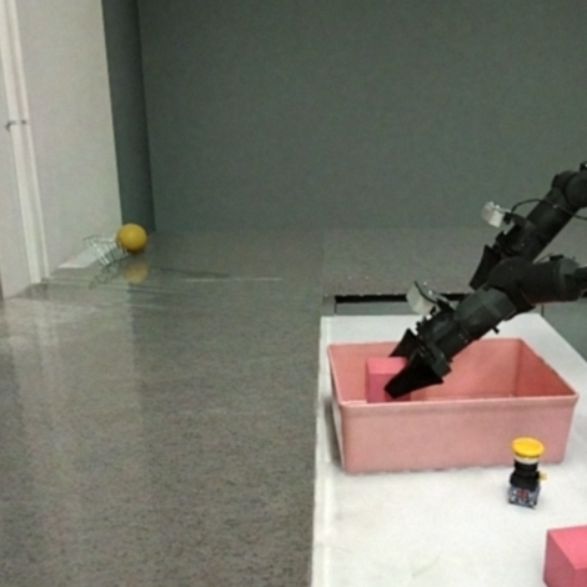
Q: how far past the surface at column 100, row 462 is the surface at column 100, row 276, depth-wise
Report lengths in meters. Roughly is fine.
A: 0.82
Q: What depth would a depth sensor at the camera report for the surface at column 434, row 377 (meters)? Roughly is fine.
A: 0.91
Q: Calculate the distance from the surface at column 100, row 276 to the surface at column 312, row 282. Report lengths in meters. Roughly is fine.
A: 0.48
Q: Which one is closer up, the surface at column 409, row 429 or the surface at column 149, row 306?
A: surface at column 409, row 429
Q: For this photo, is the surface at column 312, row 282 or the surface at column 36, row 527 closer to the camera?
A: surface at column 36, row 527
